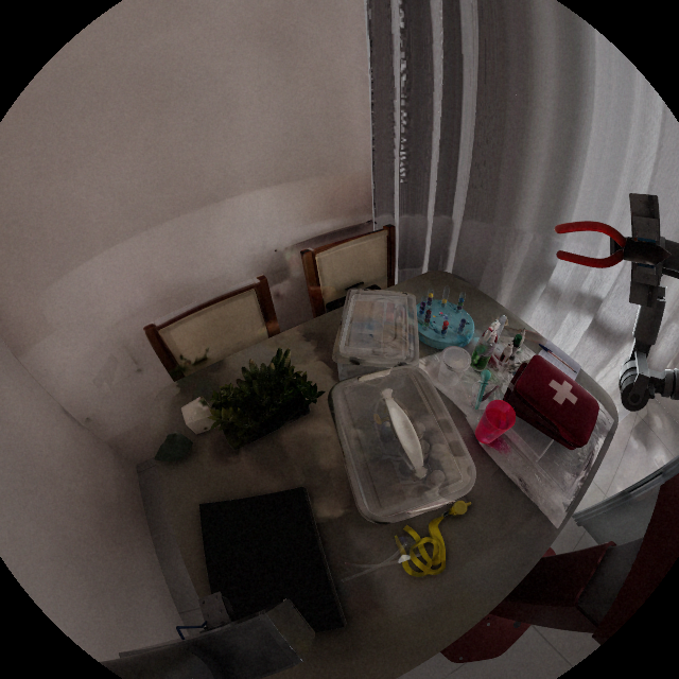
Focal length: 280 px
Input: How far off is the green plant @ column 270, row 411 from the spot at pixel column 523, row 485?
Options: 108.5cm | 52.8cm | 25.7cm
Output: 52.8cm
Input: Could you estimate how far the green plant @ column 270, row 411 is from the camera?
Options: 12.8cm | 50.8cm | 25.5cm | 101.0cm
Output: 50.8cm
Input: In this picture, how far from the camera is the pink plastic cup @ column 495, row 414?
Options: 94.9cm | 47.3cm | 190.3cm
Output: 47.3cm
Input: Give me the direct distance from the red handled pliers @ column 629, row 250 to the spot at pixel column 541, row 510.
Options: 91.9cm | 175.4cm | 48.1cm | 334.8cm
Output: 48.1cm
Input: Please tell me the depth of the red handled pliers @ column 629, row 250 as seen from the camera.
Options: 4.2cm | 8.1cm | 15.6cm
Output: 15.6cm
